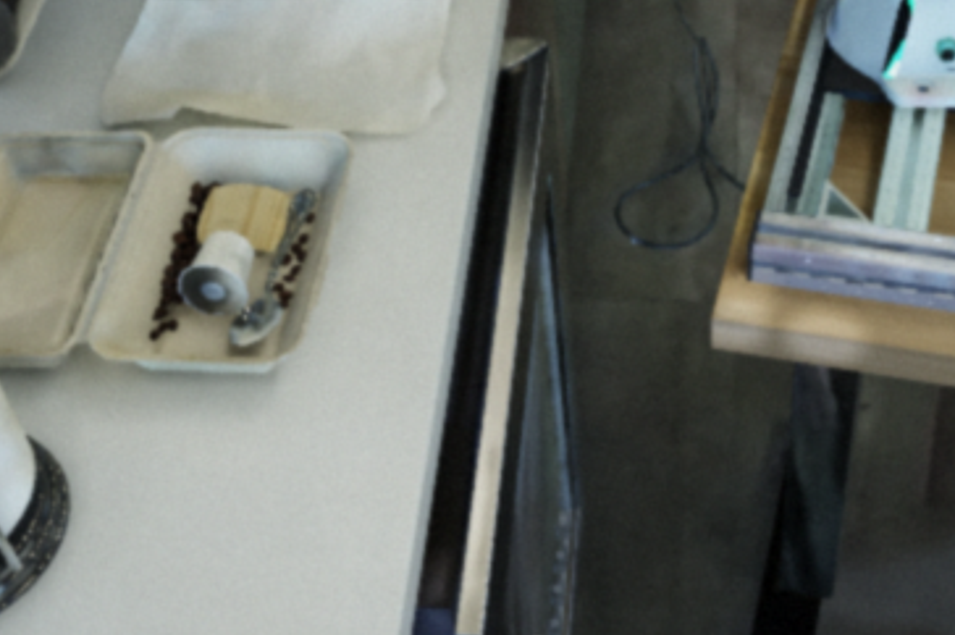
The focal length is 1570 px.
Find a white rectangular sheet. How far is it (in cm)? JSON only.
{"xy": [216, 51], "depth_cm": 135.7}
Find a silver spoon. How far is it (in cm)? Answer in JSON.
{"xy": [258, 326], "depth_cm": 113.4}
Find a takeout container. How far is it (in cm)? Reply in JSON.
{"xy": [11, 247], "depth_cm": 120.2}
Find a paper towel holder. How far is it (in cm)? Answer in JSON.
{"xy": [32, 518], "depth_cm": 100.4}
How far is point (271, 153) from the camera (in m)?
1.22
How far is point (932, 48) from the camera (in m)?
1.17
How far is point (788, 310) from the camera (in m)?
1.10
